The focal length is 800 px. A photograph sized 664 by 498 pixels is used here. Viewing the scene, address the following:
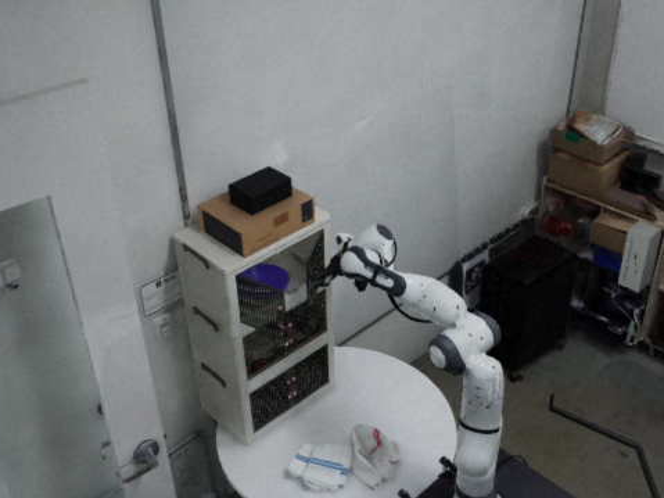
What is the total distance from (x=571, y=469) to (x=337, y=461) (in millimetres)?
1490

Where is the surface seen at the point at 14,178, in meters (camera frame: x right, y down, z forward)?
(-0.787, -0.175, 1.948)

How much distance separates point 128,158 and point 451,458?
61.40 inches

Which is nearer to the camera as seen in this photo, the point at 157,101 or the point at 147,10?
the point at 147,10

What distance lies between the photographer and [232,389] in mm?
2864

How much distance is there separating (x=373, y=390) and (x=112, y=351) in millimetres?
1211

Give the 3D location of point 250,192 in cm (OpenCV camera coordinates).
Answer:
(-26.5, -18.4, 258.6)

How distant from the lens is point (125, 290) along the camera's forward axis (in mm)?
2303

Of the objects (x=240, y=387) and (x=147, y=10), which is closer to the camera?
(x=147, y=10)

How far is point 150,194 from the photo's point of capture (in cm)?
259.6

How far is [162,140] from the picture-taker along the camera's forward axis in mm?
2547

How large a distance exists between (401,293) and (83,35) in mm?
1151

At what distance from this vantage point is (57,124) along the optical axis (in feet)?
6.41

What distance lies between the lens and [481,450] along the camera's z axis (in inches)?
89.37

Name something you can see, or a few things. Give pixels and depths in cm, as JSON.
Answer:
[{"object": "white towel", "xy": [320, 459], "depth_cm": 286.8}, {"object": "stacked white cabinet", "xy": [291, 329], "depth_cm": 287.6}, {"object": "cardboard box", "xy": [275, 221], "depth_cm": 260.8}, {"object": "black case", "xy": [246, 189], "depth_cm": 260.2}]

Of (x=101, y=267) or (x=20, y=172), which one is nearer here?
(x=20, y=172)

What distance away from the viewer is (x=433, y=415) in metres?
3.11

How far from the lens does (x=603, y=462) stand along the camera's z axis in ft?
12.65
